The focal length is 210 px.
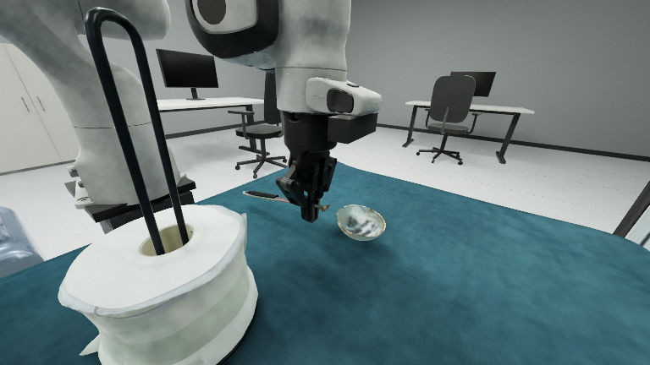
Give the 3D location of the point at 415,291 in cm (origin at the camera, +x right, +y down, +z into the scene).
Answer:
(11.3, 13.5, 26.5)

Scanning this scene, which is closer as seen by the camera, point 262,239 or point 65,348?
point 65,348

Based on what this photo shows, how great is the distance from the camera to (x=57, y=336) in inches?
8.06

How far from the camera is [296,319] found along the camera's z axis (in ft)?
0.746

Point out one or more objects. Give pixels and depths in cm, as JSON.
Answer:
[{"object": "black wire paper towel stand", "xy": [138, 182], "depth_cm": 14.2}, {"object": "ladle", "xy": [361, 229], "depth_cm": 33.3}]

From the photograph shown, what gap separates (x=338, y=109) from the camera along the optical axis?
0.230 meters

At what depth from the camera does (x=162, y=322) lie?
0.469 ft

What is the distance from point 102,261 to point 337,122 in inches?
9.07

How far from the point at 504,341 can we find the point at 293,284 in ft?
0.752

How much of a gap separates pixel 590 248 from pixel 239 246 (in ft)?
1.757

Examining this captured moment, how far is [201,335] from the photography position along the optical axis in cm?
16.7

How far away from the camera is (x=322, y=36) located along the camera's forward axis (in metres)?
0.219

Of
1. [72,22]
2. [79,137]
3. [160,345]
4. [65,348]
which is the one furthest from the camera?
[79,137]

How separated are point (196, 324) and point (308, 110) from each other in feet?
0.724

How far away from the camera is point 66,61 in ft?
1.003

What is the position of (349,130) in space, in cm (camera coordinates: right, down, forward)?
(2.6, -5.4, 22.1)

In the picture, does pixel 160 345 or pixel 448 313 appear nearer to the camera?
pixel 160 345

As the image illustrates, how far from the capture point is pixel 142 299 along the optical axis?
0.136 m
